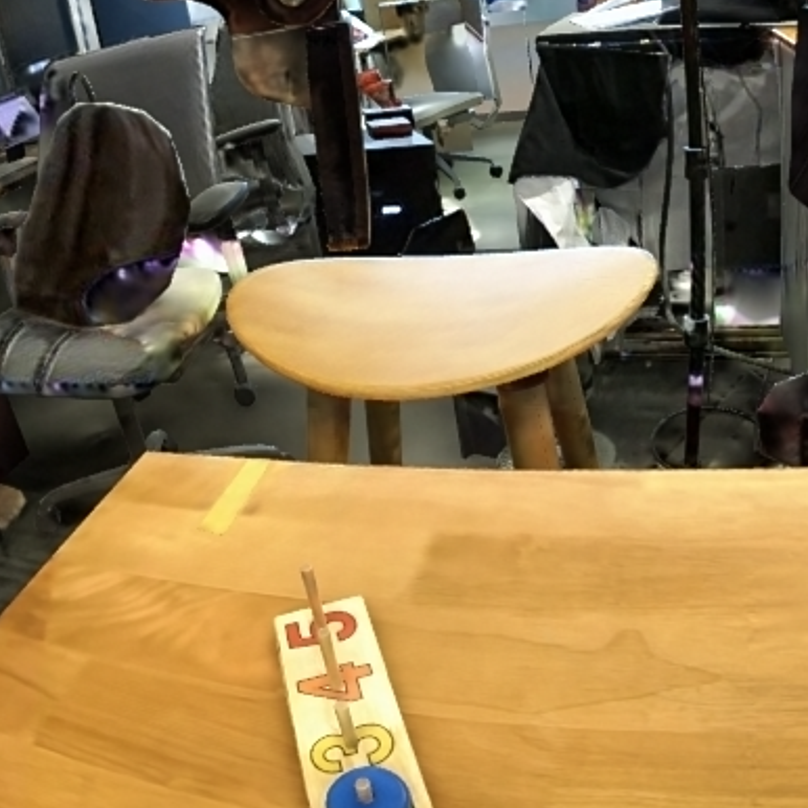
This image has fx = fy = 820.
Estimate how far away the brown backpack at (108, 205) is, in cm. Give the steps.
Actual span ≈ 43.6 cm
Endpoints: (52, 319), (152, 117)
Span in pixels = √((152 − 52)² + (319 − 117)²) = 225 px
Distance from the camera = focal length × actual span ÷ span in pixels = 820 × 43.6 ÷ 225 = 158.9 cm
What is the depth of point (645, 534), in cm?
48.0
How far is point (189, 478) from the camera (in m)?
0.63
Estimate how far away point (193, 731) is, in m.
0.39
